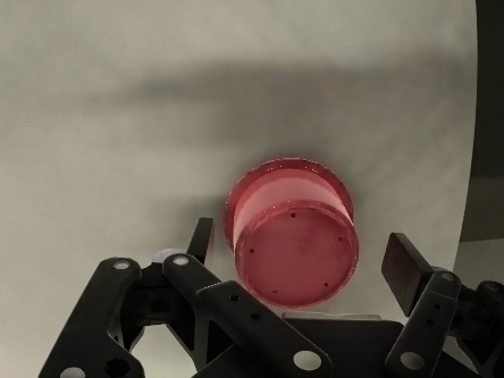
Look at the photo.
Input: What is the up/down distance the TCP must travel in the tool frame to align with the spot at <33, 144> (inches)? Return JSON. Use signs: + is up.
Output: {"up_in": 1.5}
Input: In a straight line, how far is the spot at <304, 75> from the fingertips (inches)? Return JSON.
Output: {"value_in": 3.2}
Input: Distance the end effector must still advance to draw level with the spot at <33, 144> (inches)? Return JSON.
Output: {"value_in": 1.6}
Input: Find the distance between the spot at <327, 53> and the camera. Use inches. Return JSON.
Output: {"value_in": 6.8}
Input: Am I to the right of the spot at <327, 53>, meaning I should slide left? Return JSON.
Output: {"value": false}
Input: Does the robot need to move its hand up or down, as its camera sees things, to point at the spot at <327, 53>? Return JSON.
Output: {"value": "up"}
